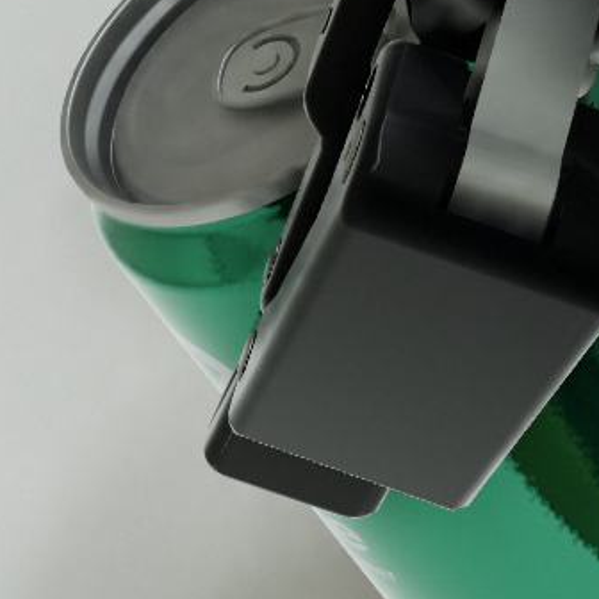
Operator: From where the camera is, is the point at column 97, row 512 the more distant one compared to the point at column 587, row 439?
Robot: Yes.
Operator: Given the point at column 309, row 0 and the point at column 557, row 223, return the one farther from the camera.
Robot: The point at column 309, row 0, it's more distant.
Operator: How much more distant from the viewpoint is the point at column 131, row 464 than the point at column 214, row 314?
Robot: 14.1 cm more distance.
